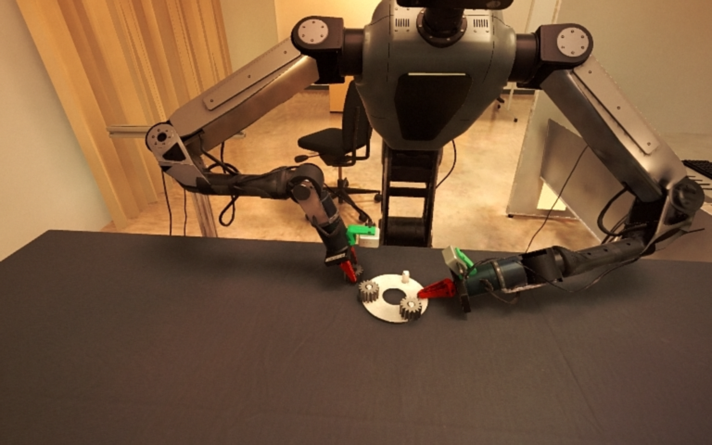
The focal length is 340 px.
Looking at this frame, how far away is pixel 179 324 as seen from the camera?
25.63 inches

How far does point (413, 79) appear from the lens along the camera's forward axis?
0.68 m

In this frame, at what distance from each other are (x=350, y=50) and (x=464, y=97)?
0.844 ft

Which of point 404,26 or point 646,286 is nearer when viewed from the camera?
point 404,26

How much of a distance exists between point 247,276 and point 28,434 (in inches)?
15.82

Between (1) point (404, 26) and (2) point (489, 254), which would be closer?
(1) point (404, 26)

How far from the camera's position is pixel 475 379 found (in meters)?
0.56

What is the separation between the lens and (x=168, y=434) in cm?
48.4

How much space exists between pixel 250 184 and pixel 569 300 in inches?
27.01

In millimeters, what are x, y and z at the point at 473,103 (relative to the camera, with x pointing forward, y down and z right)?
(748, -262, 258)

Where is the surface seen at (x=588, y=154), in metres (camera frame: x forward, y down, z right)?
(1.830, -0.367, 1.249)

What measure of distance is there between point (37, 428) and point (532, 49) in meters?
1.03

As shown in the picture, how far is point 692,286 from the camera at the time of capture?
0.75 metres

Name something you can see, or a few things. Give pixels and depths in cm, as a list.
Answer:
- swivel chair [332, 139]: 256.8 cm
- silver carrier plate [388, 314]: 66.5 cm

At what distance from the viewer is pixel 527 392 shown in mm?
540

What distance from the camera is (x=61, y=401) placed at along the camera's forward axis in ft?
1.72

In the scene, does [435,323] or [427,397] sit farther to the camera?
[435,323]

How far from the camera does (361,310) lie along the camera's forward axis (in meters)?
0.69
